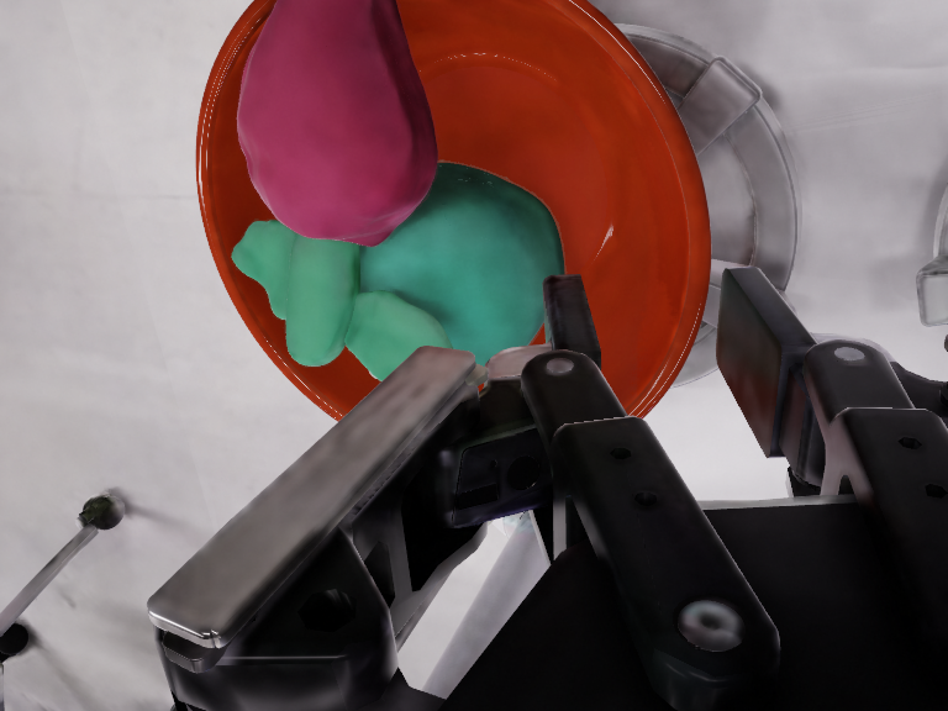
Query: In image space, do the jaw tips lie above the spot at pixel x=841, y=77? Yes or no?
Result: No.
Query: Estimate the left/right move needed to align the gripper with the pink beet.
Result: 7.3 cm to the left.
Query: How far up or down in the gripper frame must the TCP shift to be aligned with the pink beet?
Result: 1.6 cm up.
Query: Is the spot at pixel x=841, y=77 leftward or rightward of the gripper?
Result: Right.
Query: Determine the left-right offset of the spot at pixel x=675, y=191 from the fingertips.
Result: 1.7 cm to the right.
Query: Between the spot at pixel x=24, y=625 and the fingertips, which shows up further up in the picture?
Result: The fingertips.
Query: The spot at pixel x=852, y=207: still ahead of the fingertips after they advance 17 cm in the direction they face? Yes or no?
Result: No.
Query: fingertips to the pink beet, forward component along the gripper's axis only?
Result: 5.1 cm.
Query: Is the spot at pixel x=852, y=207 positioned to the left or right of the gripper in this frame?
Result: Right.
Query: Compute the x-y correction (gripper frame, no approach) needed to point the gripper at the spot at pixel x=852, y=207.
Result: 8.4 cm to the right; 1.1 cm down.
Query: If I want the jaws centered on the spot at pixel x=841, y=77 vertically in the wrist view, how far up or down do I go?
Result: 2.8 cm up.
